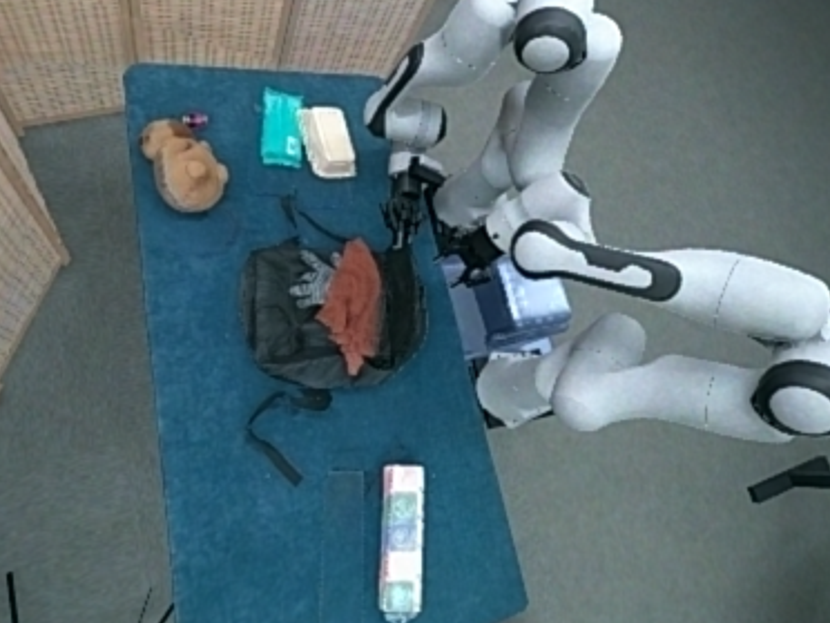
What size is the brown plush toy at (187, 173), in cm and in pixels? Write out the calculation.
True size ≈ 20.3 cm
Edges: (149, 124), (211, 205)
Apparent size = √((211 − 149)² + (205 − 124)²) = 102 px
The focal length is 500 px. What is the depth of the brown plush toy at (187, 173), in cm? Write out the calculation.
Depth = focal length × true size / apparent size = 500 × 20.3 / 102 = 99.5 cm
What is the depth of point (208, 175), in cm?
105.6
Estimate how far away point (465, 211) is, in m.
1.28
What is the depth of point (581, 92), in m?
0.86
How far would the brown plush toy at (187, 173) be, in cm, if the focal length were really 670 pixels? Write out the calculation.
Depth = focal length × true size / apparent size = 670 × 20.3 / 102 = 133.3 cm
